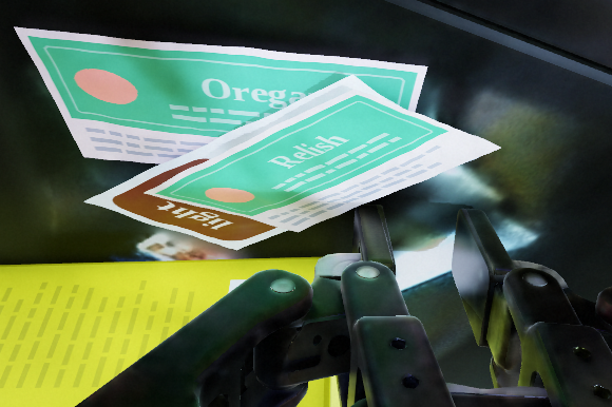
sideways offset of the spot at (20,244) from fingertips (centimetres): left by 13
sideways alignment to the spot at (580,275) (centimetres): right by 6
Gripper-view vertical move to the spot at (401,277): down
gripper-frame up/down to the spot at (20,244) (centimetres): down by 1
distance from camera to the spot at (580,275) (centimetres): 19
